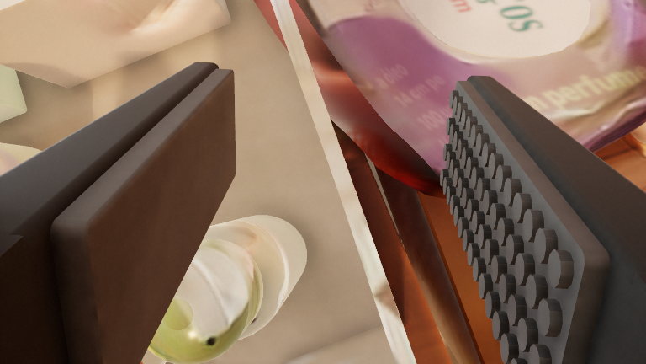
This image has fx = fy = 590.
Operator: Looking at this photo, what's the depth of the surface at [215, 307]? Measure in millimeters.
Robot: 140
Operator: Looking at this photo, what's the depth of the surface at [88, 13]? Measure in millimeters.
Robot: 203
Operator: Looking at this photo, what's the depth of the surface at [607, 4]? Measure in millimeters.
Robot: 220
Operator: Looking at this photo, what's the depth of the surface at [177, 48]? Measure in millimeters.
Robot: 266
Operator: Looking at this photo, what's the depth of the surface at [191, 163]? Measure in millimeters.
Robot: 78
